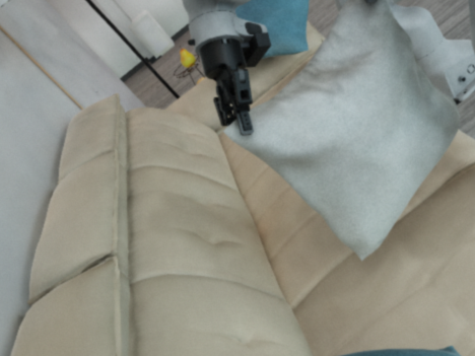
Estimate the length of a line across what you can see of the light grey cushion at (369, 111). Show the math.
True size ≈ 34.5 cm
Endpoints: (297, 193), (416, 59)
Size in the image = sqrt((416 - 297)^2 + (193 - 59)^2) = 179 px
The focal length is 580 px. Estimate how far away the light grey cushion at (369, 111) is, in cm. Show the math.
Distance from the camera = focal length * true size / size in the image = 580 * 34.5 / 179 = 111.8 cm
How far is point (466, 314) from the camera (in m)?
1.023
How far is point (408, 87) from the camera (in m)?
1.087
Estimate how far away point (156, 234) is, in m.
1.377
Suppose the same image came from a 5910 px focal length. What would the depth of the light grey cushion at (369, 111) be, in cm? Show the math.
Distance from the camera = focal length * true size / size in the image = 5910 * 34.5 / 179 = 1139.1 cm
